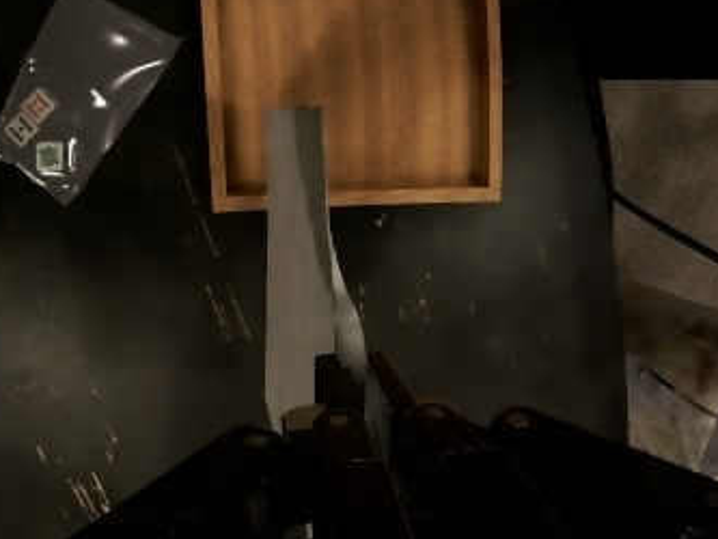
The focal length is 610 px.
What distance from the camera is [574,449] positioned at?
0.387 ft

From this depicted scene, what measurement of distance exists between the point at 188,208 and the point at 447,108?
165 mm

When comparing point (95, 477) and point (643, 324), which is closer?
point (95, 477)

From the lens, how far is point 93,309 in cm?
34.6

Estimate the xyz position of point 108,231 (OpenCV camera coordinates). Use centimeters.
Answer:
(-14.6, -2.3, 33.7)

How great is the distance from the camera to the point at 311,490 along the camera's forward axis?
12.2cm

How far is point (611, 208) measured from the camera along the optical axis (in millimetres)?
716

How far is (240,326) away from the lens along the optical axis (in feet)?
1.219

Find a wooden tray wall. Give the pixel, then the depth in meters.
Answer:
(382, 197), 0.345 meters

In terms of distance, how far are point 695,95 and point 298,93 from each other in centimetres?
79.8

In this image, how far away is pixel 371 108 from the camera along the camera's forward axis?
34.7 cm

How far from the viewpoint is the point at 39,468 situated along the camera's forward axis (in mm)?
364

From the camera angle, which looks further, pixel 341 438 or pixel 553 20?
pixel 553 20

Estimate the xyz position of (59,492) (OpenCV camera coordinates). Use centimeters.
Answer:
(-20.8, 15.9, 37.2)

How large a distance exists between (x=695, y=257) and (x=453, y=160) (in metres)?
0.765

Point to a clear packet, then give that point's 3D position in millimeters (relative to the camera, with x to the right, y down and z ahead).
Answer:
(104, 67), at (-135, -112, 299)

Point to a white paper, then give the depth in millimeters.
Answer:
(298, 240), 233 millimeters

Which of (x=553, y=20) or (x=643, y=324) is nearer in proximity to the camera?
(x=553, y=20)

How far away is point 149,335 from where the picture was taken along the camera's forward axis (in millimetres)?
359

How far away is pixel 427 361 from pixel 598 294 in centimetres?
13.9
